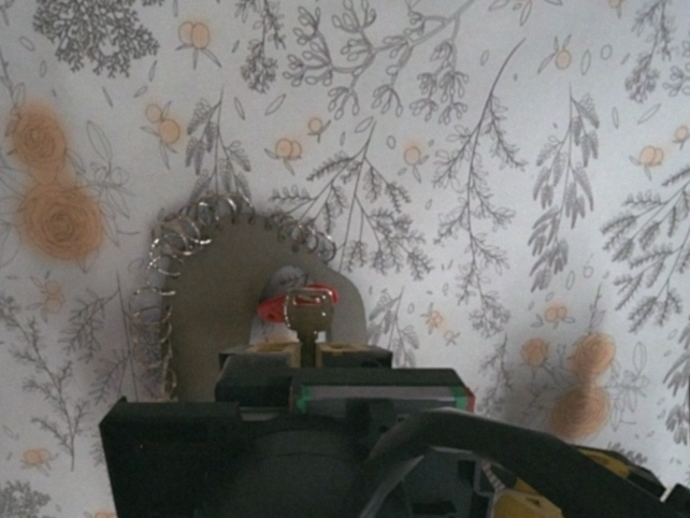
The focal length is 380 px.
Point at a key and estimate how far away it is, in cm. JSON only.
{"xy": [301, 302], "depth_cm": 20.2}
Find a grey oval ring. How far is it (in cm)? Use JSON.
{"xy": [202, 324], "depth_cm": 21.8}
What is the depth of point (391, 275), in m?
0.222
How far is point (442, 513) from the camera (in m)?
0.102
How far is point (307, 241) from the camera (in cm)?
21.5
